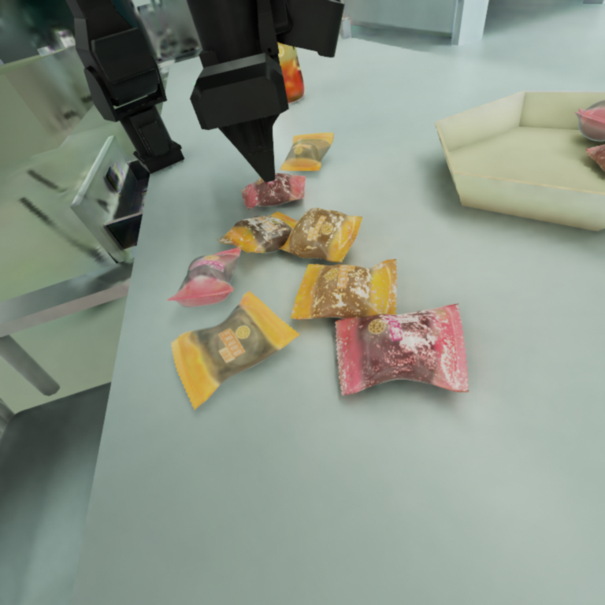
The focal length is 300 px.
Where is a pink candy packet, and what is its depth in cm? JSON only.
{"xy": [257, 192], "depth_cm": 32.5}
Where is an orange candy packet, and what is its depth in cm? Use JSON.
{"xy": [225, 344], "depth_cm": 18.9}
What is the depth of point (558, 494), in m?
0.131
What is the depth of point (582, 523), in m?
0.124
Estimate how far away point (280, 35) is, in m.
0.226
